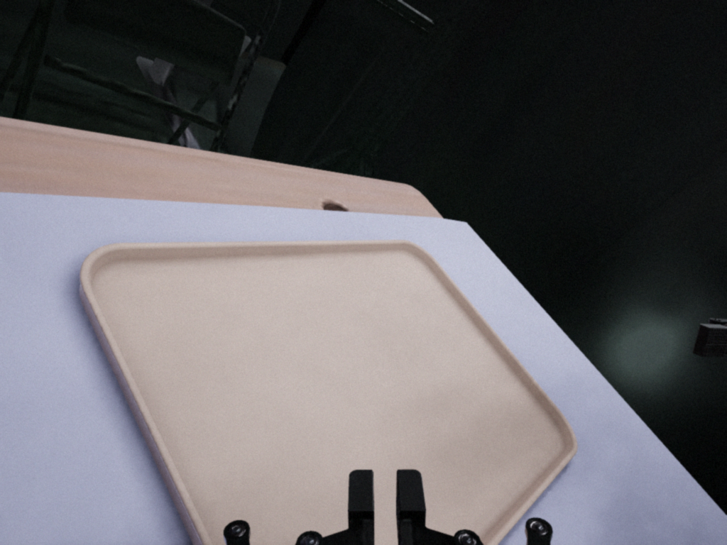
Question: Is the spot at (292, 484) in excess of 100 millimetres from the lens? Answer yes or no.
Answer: Yes.

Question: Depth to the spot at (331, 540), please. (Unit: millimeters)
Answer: 149 millimetres.

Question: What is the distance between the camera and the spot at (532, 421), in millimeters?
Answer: 478 millimetres.

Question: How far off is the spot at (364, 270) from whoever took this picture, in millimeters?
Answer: 486 millimetres.

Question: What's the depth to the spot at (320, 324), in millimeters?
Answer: 391 millimetres.

